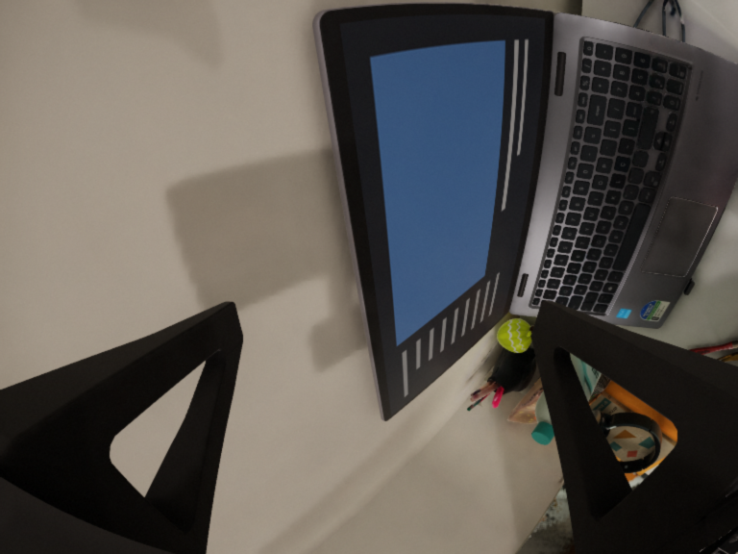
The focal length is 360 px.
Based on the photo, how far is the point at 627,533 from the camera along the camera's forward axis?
47 mm

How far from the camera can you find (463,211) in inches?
9.90

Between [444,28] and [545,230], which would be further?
[545,230]

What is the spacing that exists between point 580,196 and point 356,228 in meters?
0.256

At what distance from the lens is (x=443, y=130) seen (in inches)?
7.67

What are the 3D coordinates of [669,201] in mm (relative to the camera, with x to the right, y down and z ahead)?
(311, -78, 273)

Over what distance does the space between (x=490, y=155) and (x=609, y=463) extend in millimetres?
221

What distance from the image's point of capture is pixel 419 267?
24.9 centimetres

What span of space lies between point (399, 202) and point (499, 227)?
14.3 centimetres

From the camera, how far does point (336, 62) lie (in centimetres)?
13.2

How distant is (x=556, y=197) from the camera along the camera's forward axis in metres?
0.318

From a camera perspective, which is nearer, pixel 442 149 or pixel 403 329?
pixel 442 149

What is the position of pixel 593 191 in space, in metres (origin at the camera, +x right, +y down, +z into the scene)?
(0.223, -0.085, 0.300)

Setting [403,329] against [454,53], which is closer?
[454,53]

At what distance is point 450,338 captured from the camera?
1.155 feet

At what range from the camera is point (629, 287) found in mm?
358

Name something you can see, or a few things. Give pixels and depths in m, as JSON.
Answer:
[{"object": "headphones", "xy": [621, 420], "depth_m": 0.473}, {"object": "lime green ornament", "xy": [515, 337], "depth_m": 0.574}, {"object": "grey laptop", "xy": [437, 98], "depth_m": 0.179}]
